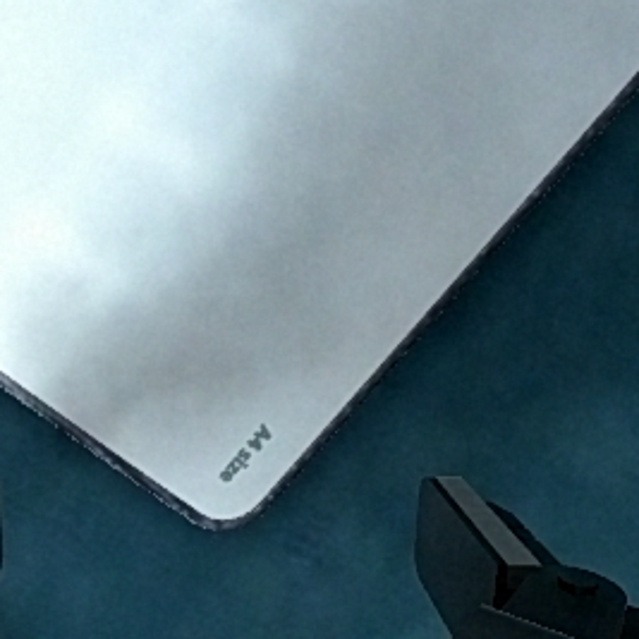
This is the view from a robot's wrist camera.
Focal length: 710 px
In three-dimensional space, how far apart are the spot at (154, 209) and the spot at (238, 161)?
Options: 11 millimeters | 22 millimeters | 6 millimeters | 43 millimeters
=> 22 millimeters
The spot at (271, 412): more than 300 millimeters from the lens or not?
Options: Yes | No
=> No
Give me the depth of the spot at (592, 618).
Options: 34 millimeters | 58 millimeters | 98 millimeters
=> 98 millimeters
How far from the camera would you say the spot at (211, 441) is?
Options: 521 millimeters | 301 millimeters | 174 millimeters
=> 174 millimeters
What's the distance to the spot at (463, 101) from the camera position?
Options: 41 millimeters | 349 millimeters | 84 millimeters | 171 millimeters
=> 171 millimeters
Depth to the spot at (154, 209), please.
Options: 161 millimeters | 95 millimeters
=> 161 millimeters
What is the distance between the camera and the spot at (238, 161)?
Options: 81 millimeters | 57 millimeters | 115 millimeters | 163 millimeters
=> 163 millimeters
